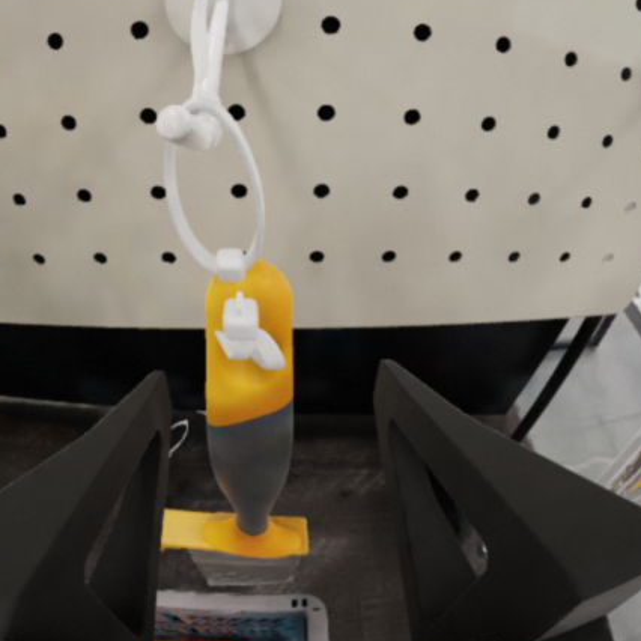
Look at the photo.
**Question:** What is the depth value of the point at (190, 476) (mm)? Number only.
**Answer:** 414

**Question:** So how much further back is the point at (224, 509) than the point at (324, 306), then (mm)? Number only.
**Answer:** 201

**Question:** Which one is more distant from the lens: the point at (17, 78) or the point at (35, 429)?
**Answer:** point at (35, 429)

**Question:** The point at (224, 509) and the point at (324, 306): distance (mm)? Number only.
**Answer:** 286

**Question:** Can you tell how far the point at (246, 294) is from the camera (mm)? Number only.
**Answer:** 74

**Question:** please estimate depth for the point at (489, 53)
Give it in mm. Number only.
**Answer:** 122

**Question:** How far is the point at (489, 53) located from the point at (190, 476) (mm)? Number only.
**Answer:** 419

